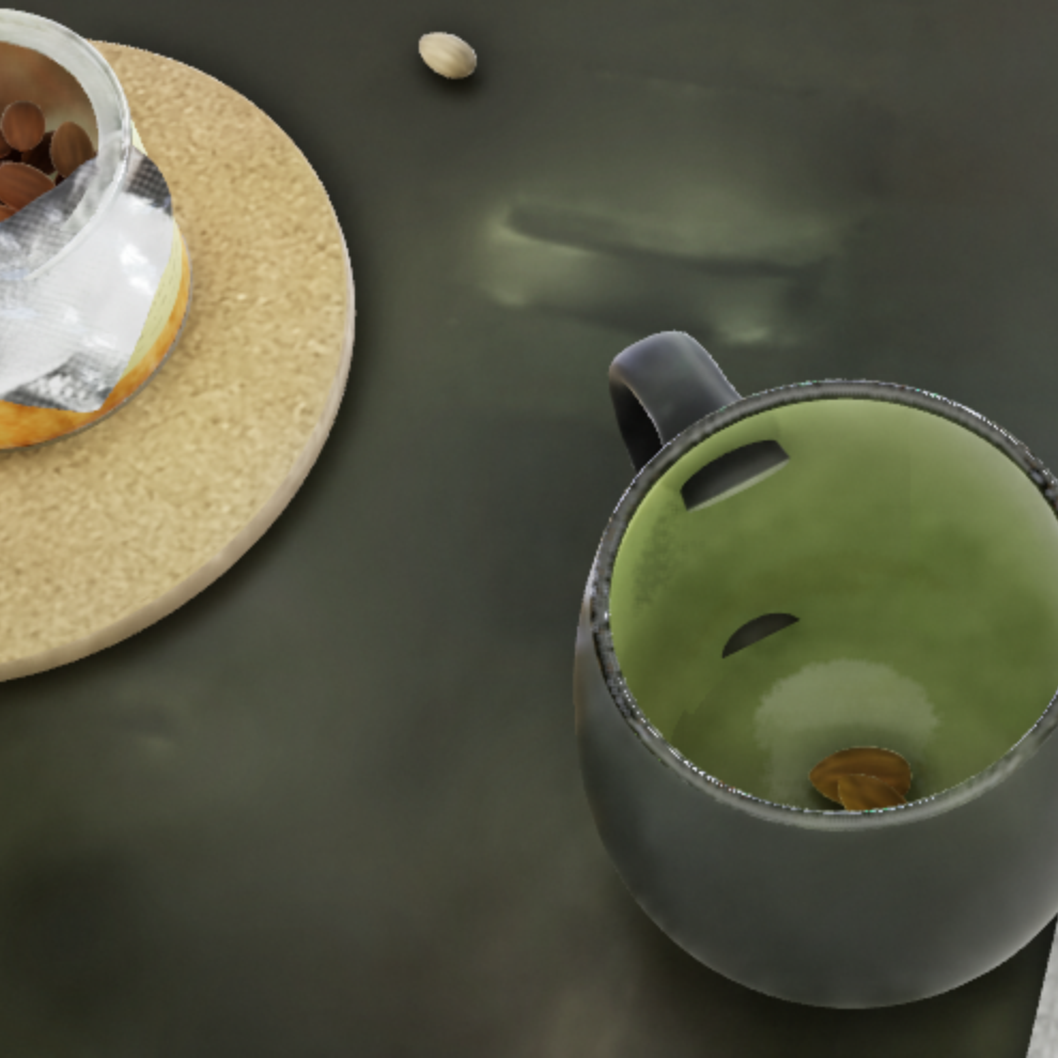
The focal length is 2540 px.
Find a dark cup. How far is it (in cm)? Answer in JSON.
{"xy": [702, 747], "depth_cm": 53.7}
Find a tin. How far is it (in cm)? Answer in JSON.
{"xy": [50, 249], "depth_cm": 55.2}
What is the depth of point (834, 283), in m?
0.61
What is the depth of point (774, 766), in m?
0.54
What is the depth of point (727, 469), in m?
0.48
